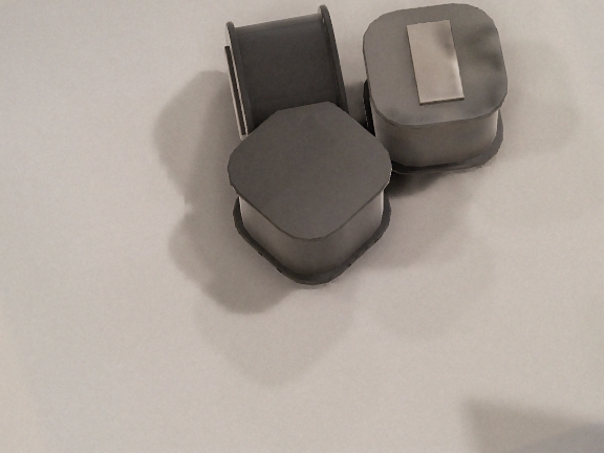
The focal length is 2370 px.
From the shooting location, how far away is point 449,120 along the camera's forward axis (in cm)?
45.7

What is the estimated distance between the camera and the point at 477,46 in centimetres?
46.4

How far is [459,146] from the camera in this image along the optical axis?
468 millimetres

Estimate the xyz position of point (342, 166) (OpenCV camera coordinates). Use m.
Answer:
(0.008, -0.012, 0.453)

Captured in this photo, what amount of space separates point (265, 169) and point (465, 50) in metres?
0.047

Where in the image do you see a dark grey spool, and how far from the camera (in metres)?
(433, 125), 0.456 metres

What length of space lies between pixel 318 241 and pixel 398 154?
0.031 meters

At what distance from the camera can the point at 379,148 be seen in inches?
17.88

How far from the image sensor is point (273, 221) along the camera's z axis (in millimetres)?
448

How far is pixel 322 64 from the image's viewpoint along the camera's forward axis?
459 mm

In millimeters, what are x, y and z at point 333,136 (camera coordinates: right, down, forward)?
(6, -17, 456)

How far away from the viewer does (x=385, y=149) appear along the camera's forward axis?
0.454 metres

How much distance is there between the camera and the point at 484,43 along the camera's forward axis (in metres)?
0.464
